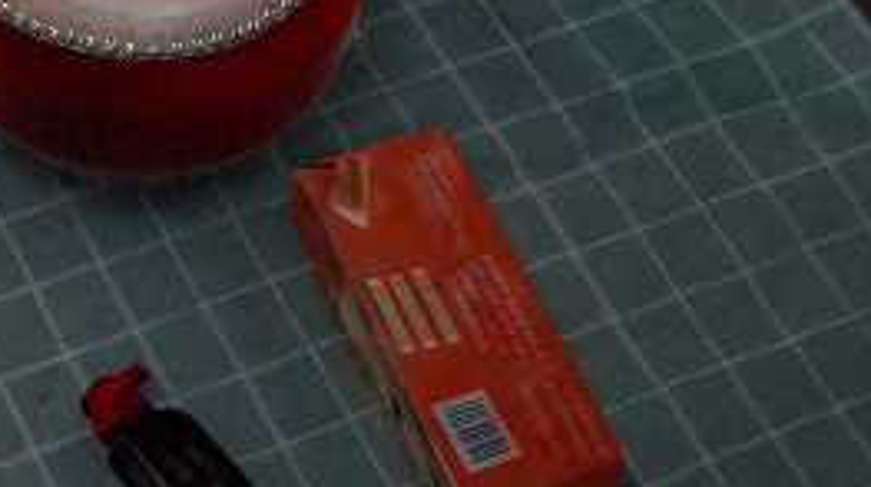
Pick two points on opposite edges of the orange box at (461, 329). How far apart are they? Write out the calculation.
Real span ≈ 9.5 cm
Edges: (372, 377), (535, 291)
Span in the image = √((535 − 372)² + (377 − 291)²) = 184 px
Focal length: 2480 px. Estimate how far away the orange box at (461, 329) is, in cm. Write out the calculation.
Depth = focal length × real span ÷ span in the image = 2480 × 9.5 ÷ 184 = 128.0 cm
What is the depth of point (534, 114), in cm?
139.0
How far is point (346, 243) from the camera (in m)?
1.289
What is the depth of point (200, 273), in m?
1.330
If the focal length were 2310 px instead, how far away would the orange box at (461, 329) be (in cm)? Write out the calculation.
Depth = focal length × real span ÷ span in the image = 2310 × 9.5 ÷ 184 = 119.3 cm
